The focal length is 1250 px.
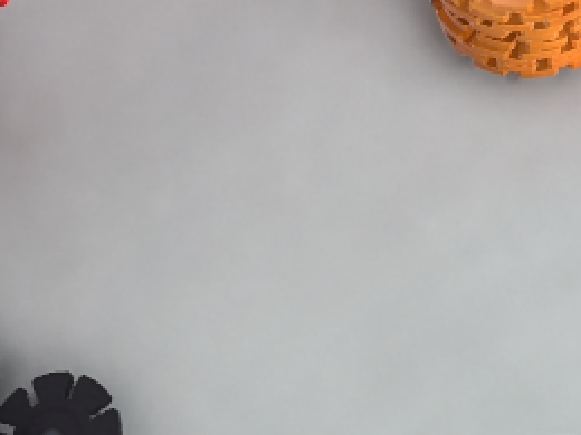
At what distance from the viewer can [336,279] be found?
0.907 ft

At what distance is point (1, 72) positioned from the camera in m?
0.319

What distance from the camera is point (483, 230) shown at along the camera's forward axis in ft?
0.898

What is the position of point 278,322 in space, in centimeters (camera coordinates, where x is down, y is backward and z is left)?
(2.3, -27.5, 0.3)

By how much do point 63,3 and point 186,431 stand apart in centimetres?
12.0

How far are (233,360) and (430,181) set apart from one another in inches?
2.33

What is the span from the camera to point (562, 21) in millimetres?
266

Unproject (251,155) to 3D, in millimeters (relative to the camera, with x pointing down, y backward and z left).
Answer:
(-15, -294, 9)

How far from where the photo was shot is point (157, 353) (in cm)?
27.9

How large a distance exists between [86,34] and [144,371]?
0.092m

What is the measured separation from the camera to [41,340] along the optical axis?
286mm

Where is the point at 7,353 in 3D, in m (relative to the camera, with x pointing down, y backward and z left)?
(0.032, -0.287, 0.066)

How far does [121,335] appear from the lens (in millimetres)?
282

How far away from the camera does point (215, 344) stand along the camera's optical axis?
27.7 cm

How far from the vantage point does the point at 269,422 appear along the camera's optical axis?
0.875ft
